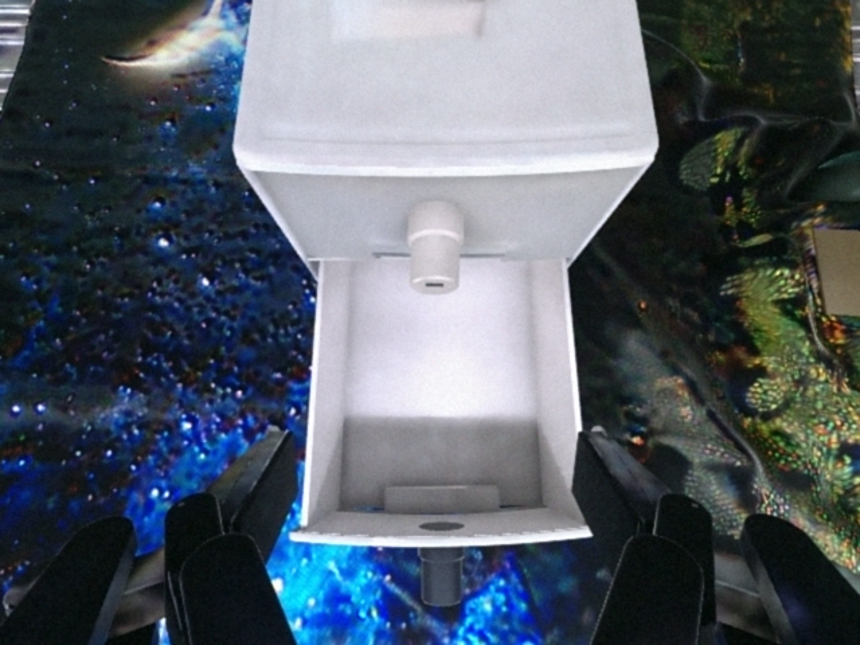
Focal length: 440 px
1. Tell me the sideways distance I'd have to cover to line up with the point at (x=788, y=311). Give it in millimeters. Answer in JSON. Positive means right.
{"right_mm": 269}
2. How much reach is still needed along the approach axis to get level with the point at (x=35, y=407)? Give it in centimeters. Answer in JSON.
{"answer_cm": 18}
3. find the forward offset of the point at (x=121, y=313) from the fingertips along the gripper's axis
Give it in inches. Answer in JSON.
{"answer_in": 9}
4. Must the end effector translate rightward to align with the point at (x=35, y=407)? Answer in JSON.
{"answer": false}
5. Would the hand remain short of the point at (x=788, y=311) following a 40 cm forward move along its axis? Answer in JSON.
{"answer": false}
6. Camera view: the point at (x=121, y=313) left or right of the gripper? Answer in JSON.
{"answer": "left"}
